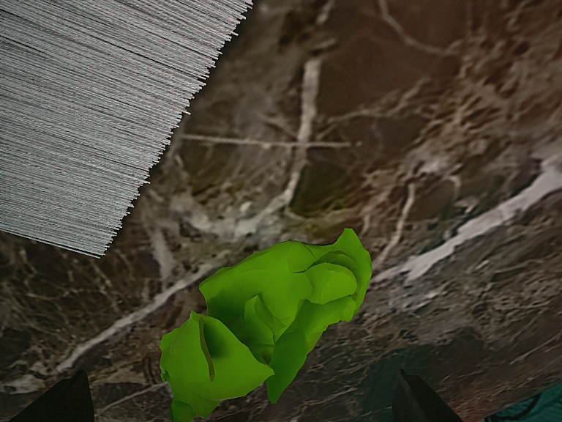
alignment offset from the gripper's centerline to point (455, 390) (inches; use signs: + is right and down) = 3.6, 3.1
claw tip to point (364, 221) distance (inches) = 2.2
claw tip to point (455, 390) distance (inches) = 5.6
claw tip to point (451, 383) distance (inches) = 5.3
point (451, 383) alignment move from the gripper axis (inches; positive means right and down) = 3.4, 2.8
